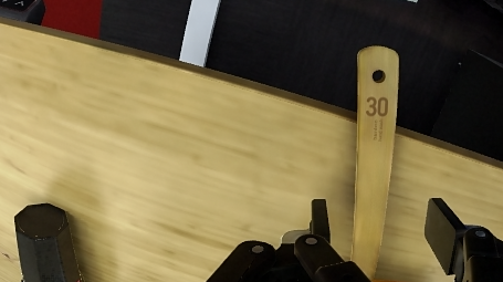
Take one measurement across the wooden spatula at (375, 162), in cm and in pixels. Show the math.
Physical span ≈ 2.2 cm
Endpoints: (356, 162), (392, 163)
Apparent span = sqrt((392 - 356)^2 + (163 - 162)^2) = 36 px
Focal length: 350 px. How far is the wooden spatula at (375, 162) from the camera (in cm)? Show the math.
Depth = focal length * physical span / apparent span = 350 * 2.2 / 36 = 21.4 cm
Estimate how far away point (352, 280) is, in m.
0.089
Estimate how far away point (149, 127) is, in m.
0.220
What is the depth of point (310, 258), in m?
0.107
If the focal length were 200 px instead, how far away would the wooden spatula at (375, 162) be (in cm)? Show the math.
Depth = focal length * physical span / apparent span = 200 * 2.2 / 36 = 12.2 cm
